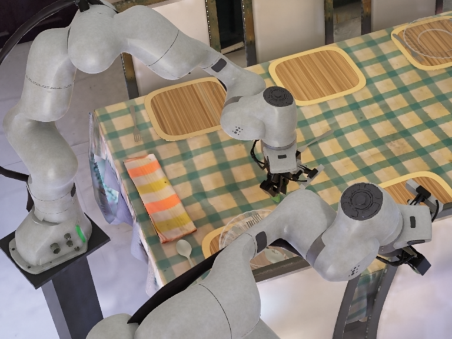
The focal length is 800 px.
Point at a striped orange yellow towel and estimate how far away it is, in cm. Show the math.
Pixel: (170, 209)
Endpoints: (142, 203), (173, 188)
Span in the image = sqrt((173 - 142)^2 + (203 - 188)^2) = 34 px
Real span: about 9.9 cm
Depth = focal length * real span / span in the image = 800 * 9.9 / 34 = 232.9 cm
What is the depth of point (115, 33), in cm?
171.0
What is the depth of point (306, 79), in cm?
259.2
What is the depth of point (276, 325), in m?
1.963
